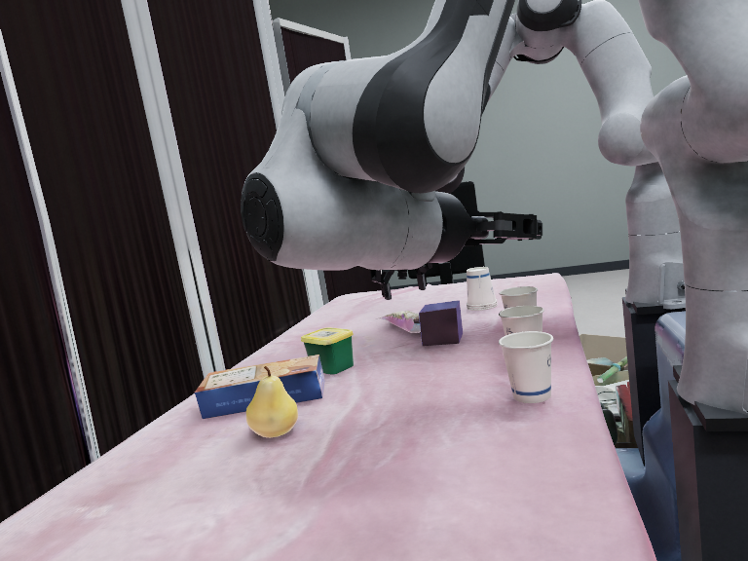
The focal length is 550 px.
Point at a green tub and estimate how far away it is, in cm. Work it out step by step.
Location: (331, 360)
Endpoints: (328, 344), (332, 374)
Apparent size = sqrt((332 - 328)**2 + (374 - 344)**2) = 30 px
Physical size ~ 5.8 cm
Depth = focal length * physical size / apparent size = 550 * 5.8 / 30 = 106.3 cm
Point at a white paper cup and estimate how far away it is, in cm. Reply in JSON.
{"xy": [532, 351], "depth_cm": 72.5}
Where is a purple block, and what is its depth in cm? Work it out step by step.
Location: (444, 320)
Endpoints: (419, 325), (461, 321)
Apparent size = sqrt((461 - 419)**2 + (325 - 321)**2) = 42 px
Physical size ~ 8.3 cm
Depth = focal length * physical size / apparent size = 550 * 8.3 / 42 = 108.7 cm
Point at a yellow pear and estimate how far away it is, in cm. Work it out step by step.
Location: (279, 408)
Endpoints: (262, 436), (283, 386)
Apparent size = sqrt((283 - 262)**2 + (436 - 386)**2) = 54 px
Physical size ~ 7.3 cm
Depth = focal length * physical size / apparent size = 550 * 7.3 / 54 = 74.4 cm
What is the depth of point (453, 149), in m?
0.382
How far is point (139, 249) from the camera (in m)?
1.305
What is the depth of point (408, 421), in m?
0.753
